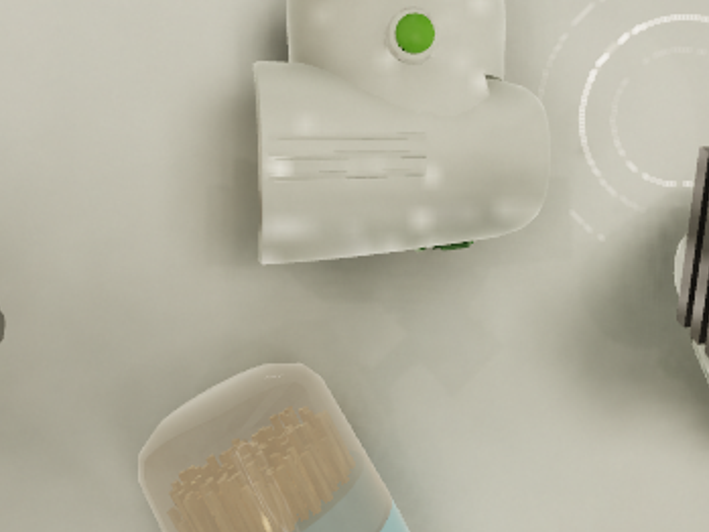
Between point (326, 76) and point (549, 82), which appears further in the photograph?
point (549, 82)

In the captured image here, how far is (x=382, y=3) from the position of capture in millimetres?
128

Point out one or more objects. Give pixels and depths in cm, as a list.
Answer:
- white repellent heater [429, 139]: 12.9 cm

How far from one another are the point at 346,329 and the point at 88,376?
0.203ft

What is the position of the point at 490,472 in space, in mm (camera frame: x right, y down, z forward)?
(32, 48, 183)

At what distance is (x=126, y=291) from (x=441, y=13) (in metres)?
0.098

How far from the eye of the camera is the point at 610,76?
0.169m

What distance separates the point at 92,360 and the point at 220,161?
0.184ft

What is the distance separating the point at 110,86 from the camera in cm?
17.5

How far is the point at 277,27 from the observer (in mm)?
171

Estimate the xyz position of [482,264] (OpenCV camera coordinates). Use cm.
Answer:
(2.9, 0.0, 17.6)

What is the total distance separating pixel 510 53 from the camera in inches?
6.66

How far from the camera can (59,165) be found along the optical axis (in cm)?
17.8

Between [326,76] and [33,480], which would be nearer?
[326,76]

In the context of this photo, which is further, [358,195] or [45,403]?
[45,403]

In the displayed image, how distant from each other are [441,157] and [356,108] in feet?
0.054

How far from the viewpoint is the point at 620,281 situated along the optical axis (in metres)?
0.175

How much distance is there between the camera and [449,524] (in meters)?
0.185
